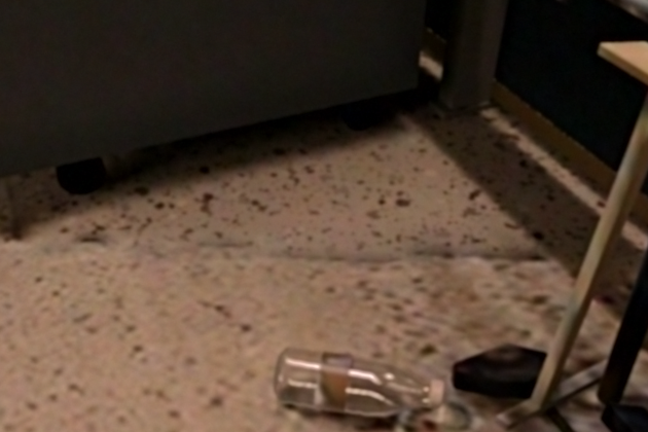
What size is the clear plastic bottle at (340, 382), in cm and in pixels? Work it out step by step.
Physical size ≈ 16.7 cm
Endpoints: (273, 373), (442, 397)
Size in pixels = √((442 - 273)² + (397 - 373)²) = 171 px
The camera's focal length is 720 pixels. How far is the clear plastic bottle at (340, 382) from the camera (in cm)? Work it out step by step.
Depth = focal length · physical size / size in pixels = 720 · 16.7 / 171 = 70.3 cm
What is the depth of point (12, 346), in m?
0.80
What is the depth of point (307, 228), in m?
0.95
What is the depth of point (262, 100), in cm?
95.9
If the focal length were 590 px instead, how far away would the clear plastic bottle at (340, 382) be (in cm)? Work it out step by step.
Depth = focal length · physical size / size in pixels = 590 · 16.7 / 171 = 57.6 cm
